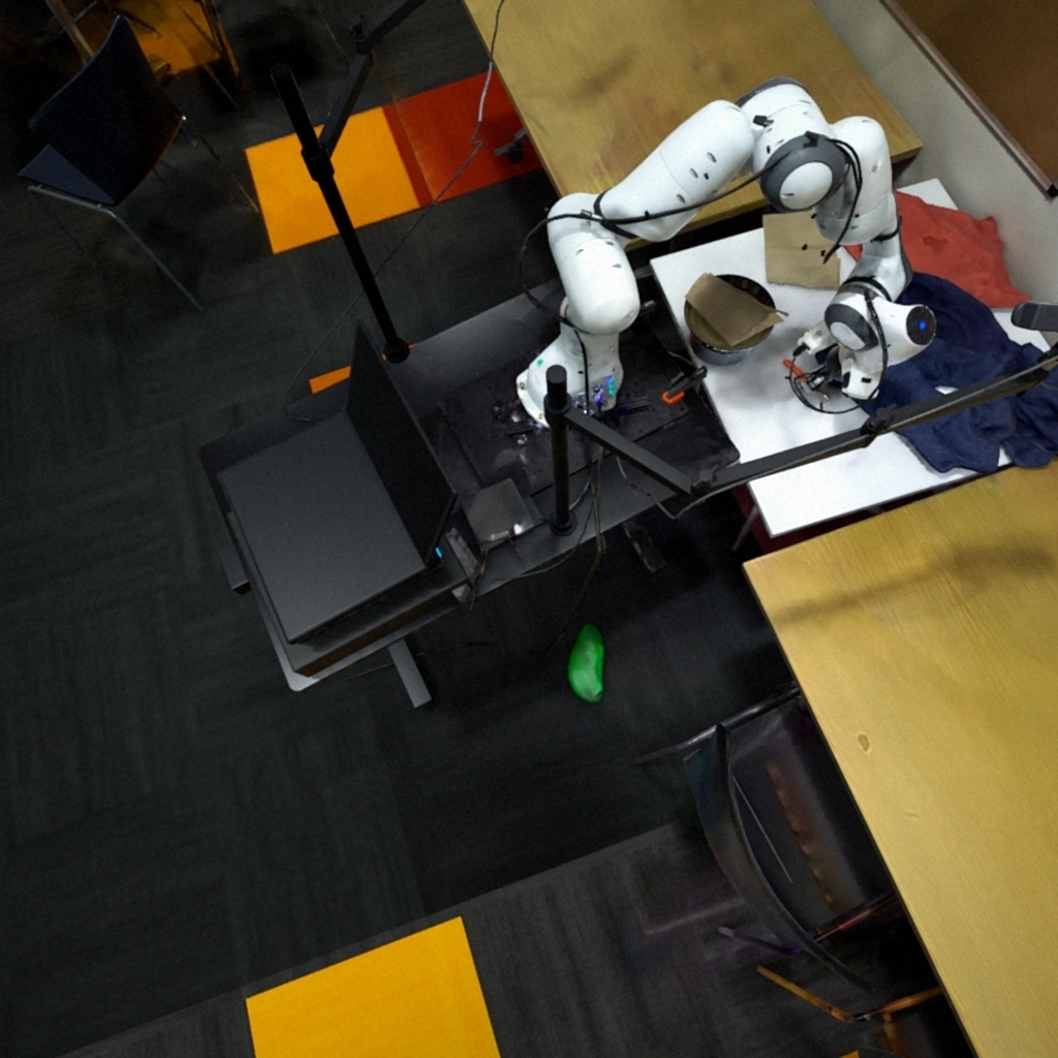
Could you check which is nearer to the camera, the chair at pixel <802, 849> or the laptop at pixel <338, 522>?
The laptop
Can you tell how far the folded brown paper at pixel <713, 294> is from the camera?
1.51 meters
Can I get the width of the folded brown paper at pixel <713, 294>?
0.11 meters
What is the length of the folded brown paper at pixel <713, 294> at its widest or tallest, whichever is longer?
0.18 meters
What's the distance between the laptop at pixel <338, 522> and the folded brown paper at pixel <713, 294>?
0.94 meters
